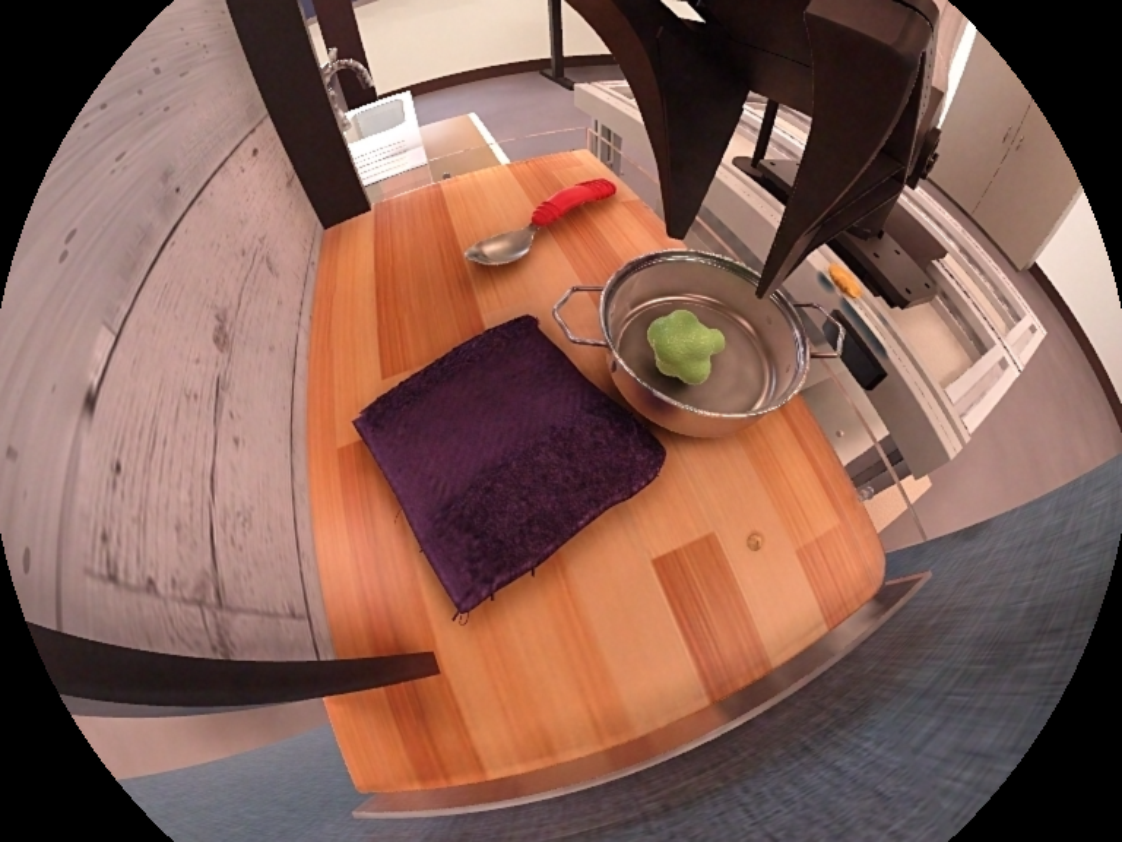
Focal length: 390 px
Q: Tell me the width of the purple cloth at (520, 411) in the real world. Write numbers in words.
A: Ninety-eight millimetres.
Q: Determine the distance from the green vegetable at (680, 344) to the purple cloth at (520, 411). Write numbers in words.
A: Seventy-two millimetres.
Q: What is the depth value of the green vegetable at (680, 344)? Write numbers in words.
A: One hundred fifty-seven millimetres.
